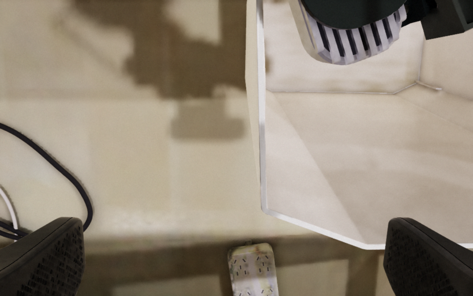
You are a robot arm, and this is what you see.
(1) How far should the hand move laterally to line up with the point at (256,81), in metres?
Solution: 0.014m right
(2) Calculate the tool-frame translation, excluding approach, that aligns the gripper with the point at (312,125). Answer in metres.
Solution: 0.081m right; 0.059m down
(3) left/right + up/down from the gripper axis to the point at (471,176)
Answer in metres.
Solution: 0.179m right; 0.055m down
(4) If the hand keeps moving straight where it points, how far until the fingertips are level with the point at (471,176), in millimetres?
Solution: 190mm
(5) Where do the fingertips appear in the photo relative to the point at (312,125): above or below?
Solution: below
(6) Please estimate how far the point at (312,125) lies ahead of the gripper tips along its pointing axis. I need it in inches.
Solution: 13.5in
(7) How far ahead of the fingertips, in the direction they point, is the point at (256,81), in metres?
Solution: 0.164m
